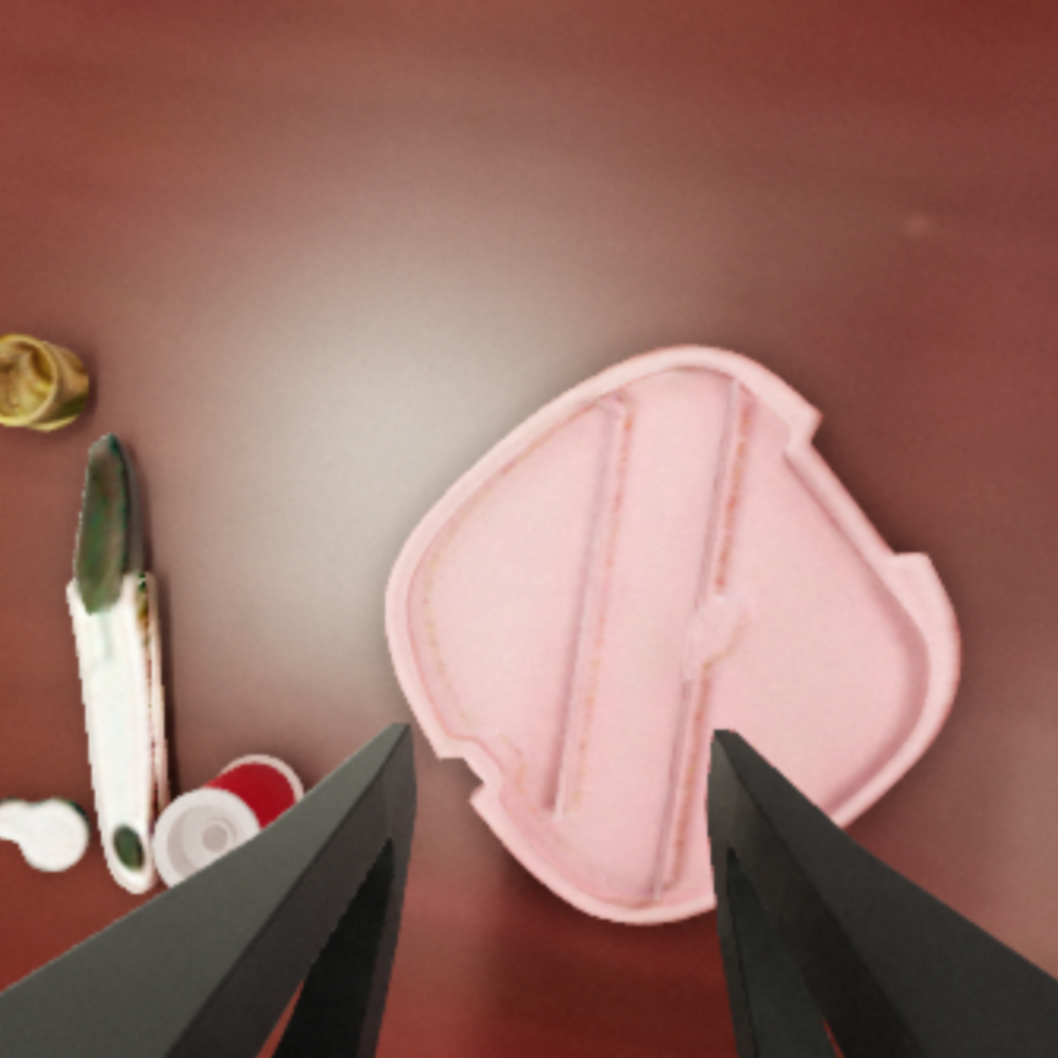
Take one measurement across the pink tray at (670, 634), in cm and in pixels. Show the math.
True size ≈ 10.4 cm
Opposite edges: (478, 776), (852, 500)
Size in pixels = √((852 − 478)² + (776 − 500)²) = 465 px
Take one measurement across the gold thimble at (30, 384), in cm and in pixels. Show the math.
True size ≈ 2.1 cm
Opposite edges: (30, 334), (30, 426)
Size in pixels = 426 − 334 = 92 px
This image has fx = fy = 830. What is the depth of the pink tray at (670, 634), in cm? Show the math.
Distance from the camera = focal length × true size ÷ size in pixels = 830 × 10.4 ÷ 465 = 18.6 cm
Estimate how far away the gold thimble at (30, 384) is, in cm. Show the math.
Distance from the camera = focal length × true size ÷ size in pixels = 830 × 2.1 ÷ 92 = 18.9 cm
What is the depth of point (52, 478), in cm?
20.4
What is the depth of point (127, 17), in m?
0.208
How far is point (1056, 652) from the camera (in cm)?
18.9
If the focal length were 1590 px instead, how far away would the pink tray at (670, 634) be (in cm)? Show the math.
Distance from the camera = focal length × true size ÷ size in pixels = 1590 × 10.4 ÷ 465 = 35.6 cm
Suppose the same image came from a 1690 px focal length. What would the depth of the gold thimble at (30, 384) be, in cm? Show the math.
Distance from the camera = focal length × true size ÷ size in pixels = 1690 × 2.1 ÷ 92 = 38.6 cm
